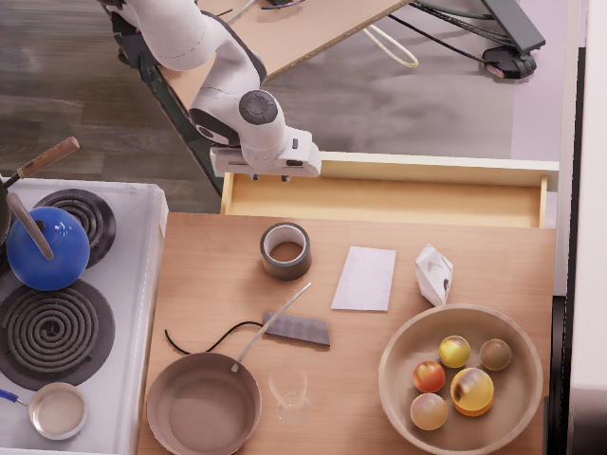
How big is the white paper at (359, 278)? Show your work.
Physical size ≈ 9.6 cm
Edges: (340, 276), (391, 283)
Size in the image = √((391 − 340)² + (283 − 276)²) = 51 px
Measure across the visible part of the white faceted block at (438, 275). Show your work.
Physical size ≈ 6.5 cm
Edges: (416, 275), (451, 275)
Size in the image = 451 − 416 = 35 px
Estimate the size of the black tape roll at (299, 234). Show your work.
Physical size ≈ 11.0 cm
Edges: (280, 222), (292, 280)
Size in the image = √((292 − 280)² + (280 − 222)²) = 59 px
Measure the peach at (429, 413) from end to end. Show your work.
Physical size ≈ 6.4 cm
Edges: (429, 393), (429, 430)
Size in the image = 430 − 393 = 37 px
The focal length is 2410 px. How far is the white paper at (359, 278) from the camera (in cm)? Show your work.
Depth = focal length × physical size ÷ size in the image = 2410 × 9.6 ÷ 51 = 453.6 cm
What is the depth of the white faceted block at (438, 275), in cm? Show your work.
Depth = focal length × physical size ÷ size in the image = 2410 × 6.5 ÷ 35 = 447.6 cm
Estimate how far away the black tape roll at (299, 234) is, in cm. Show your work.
Depth = focal length × physical size ÷ size in the image = 2410 × 11.0 ÷ 59 = 449.3 cm
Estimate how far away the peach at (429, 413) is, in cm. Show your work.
Depth = focal length × physical size ÷ size in the image = 2410 × 6.4 ÷ 37 = 416.9 cm
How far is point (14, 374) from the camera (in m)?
4.43
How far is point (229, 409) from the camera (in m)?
4.40
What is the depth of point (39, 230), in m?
4.33
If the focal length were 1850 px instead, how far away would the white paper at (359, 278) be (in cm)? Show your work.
Depth = focal length × physical size ÷ size in the image = 1850 × 9.6 ÷ 51 = 348.2 cm
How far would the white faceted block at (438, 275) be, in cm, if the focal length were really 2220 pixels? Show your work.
Depth = focal length × physical size ÷ size in the image = 2220 × 6.5 ÷ 35 = 412.3 cm
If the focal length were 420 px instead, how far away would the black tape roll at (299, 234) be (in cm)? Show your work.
Depth = focal length × physical size ÷ size in the image = 420 × 11.0 ÷ 59 = 78.3 cm
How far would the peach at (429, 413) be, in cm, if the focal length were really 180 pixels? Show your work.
Depth = focal length × physical size ÷ size in the image = 180 × 6.4 ÷ 37 = 31.1 cm
